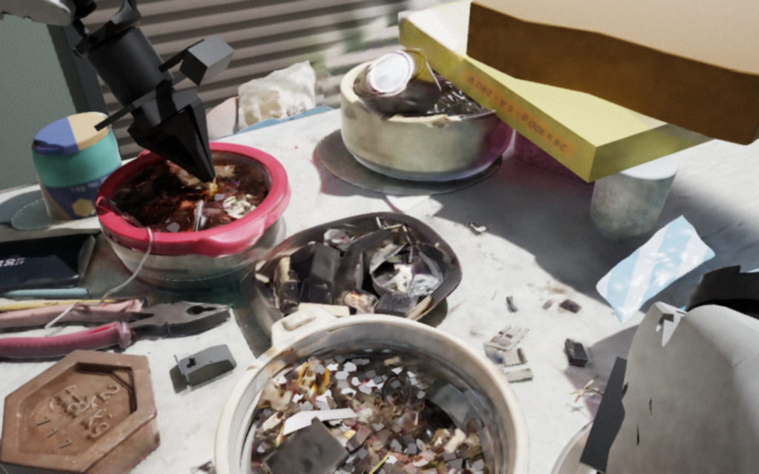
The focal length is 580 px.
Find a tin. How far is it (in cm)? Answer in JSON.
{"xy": [375, 88], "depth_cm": 67.0}
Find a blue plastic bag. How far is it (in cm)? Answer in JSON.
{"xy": [663, 261], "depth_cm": 45.5}
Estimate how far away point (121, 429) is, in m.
0.40
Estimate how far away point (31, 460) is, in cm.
38.0
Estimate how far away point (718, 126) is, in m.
0.50
